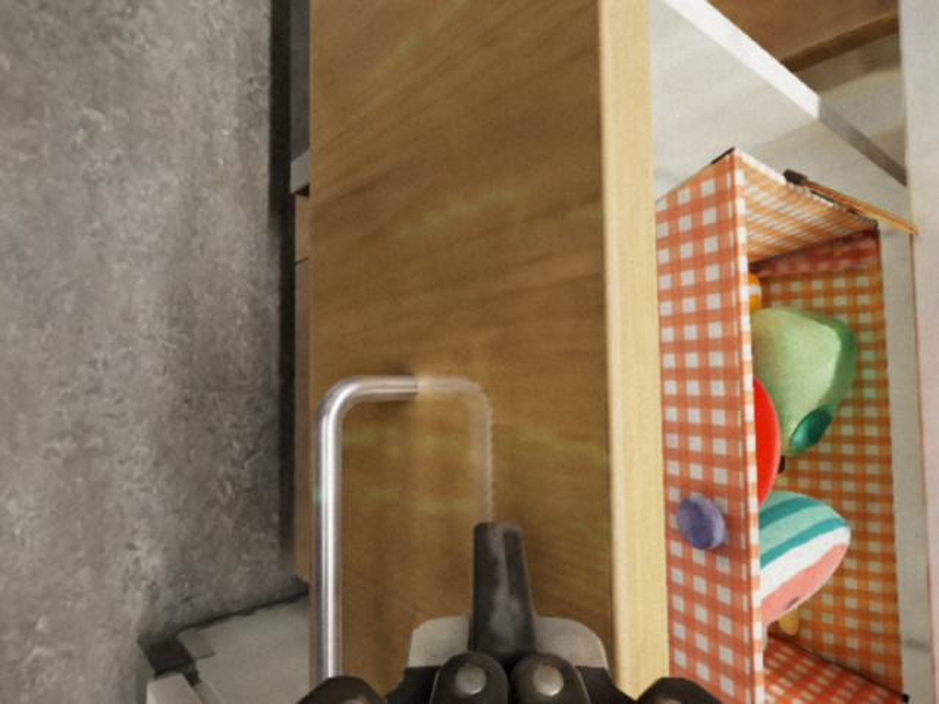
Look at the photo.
Input: What's the approach-axis offset to the surface at (831,407) from the fingertips (centimetres)? Reply in plain English.
Output: 15.0 cm from the fingertips.
Input: Project the fingertip-to-surface at (489,253) vector onto the approach axis: how long is it (centimetres)? Reply in plain English.
Output: 3.8 cm more.
Input: What side-to-side motion aligns the claw with the surface at (812,37) (centimetres)? Reply in plain English.
Output: Probably 17.8 cm to the right.
